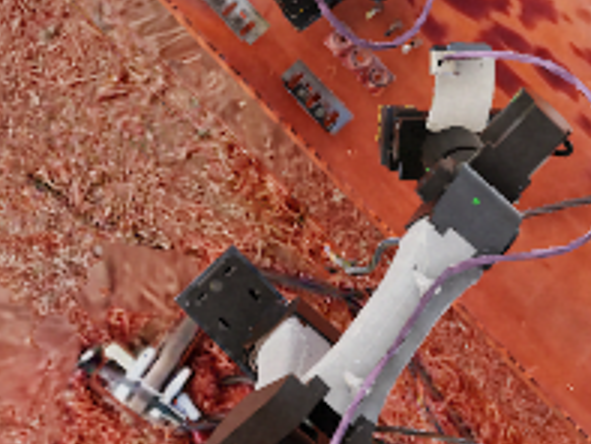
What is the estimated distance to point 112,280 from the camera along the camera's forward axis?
2.442m

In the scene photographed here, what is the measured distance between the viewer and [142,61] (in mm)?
2445

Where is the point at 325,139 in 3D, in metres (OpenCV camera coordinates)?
(0.030, -0.083, 1.699)

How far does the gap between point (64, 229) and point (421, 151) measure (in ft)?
3.388

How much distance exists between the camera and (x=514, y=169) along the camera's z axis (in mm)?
1381

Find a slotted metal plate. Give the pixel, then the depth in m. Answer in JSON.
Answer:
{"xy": [301, 70], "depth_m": 1.690}

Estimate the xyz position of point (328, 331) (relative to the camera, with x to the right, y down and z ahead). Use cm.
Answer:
(3.0, 10.0, 154.3)

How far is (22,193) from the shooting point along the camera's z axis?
242.5 cm

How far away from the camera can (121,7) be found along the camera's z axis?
2442mm

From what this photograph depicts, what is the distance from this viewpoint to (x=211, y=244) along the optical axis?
2.459m

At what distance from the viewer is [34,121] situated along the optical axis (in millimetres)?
2430

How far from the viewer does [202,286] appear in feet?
5.450

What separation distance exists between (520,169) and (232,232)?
1.119 m

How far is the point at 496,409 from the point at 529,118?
122.2 centimetres
